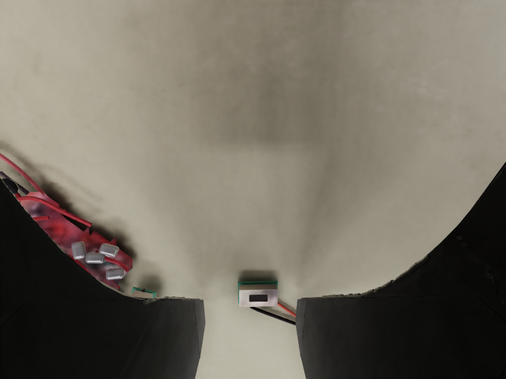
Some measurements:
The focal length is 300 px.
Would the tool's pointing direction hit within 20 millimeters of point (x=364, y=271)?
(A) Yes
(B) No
B
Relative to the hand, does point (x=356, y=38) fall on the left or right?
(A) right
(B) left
A
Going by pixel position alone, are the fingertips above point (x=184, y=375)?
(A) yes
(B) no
A
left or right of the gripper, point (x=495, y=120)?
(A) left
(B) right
B
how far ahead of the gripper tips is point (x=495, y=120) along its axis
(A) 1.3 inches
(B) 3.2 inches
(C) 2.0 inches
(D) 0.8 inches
D
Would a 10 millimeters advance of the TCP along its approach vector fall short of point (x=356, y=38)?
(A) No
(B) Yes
B
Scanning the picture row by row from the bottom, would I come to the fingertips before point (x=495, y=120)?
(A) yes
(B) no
A
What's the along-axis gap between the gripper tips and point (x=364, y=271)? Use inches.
0.5 inches.
